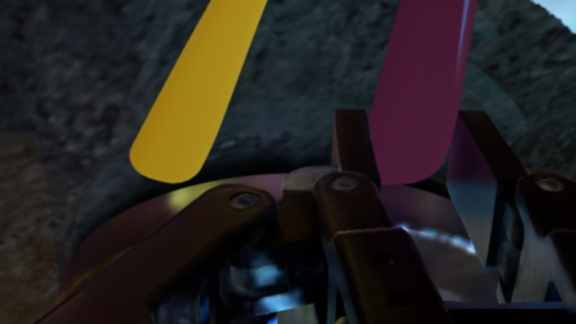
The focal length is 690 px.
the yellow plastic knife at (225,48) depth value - 17.6 cm.
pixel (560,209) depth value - 11.6 cm.
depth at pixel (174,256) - 10.5 cm.
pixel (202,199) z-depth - 12.0 cm.
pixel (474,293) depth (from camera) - 23.3 cm.
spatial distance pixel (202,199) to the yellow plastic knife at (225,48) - 6.6 cm.
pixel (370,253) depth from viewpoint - 9.7 cm.
